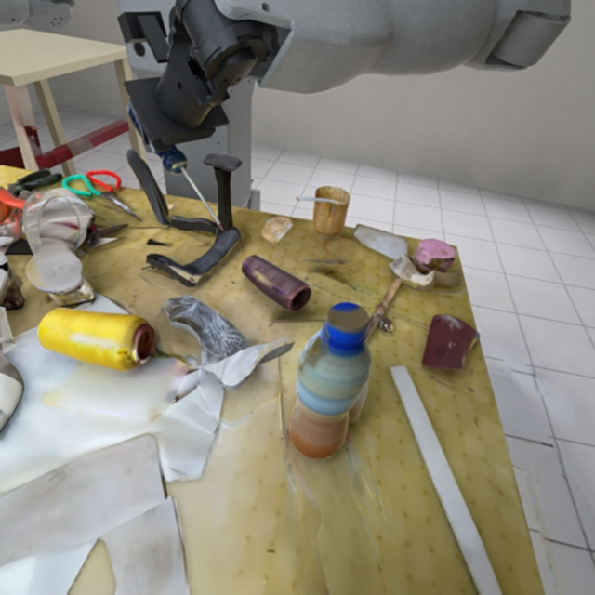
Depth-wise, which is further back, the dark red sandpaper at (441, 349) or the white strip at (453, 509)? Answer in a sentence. Checking the dark red sandpaper at (441, 349) against the white strip at (453, 509), the farther from the camera turns out to be the dark red sandpaper.
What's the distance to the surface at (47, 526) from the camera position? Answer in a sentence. The surface at (47, 526) is at a depth of 33.0 cm.
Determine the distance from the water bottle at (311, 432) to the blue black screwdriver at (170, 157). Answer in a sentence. A string stretched from the water bottle at (311, 432) to the blue black screwdriver at (170, 157) would measure 38.2 cm.
